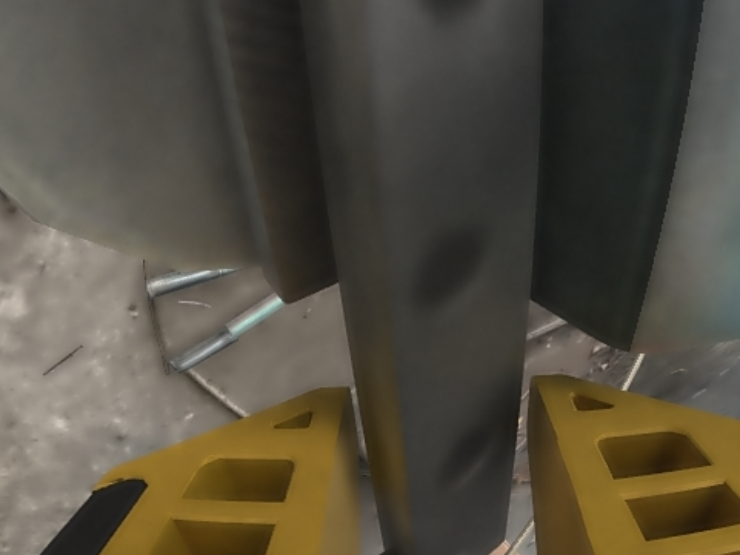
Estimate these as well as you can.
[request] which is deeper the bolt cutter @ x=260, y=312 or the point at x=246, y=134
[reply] bolt cutter @ x=260, y=312
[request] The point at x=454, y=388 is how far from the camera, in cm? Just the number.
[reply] 7.7
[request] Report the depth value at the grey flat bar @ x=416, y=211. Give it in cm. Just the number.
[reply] 5.8
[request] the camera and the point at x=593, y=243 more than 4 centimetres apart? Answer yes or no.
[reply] yes
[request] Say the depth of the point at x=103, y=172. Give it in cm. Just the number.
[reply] 6.8
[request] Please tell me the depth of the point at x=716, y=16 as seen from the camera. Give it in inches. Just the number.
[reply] 1.9
